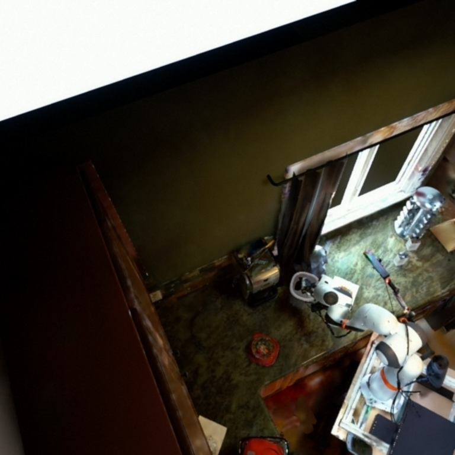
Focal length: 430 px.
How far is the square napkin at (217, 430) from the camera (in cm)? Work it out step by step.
True size ≈ 10.2 cm
Edge pixels: (206, 436), (225, 427)
Size in the image = √((225 - 206)² + (436 - 427)²) = 21 px
Depth = focal length · true size / size in the image = 430 · 10.2 / 21 = 208.9 cm
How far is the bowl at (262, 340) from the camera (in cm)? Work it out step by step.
True size ≈ 12.0 cm
Edge pixels: (251, 347), (274, 347)
Size in the image = 274 - 251 = 23 px
Depth = focal length · true size / size in the image = 430 · 12.0 / 23 = 224.3 cm
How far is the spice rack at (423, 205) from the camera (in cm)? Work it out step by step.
True size ≈ 17.2 cm
Edge pixels: (406, 205), (432, 222)
Size in the image = √((432 - 406)² + (222 - 205)²) = 31 px
Depth = focal length · true size / size in the image = 430 · 17.2 / 31 = 238.6 cm
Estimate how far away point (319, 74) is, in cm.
145.6
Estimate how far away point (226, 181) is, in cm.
173.6
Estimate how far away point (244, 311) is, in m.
2.472
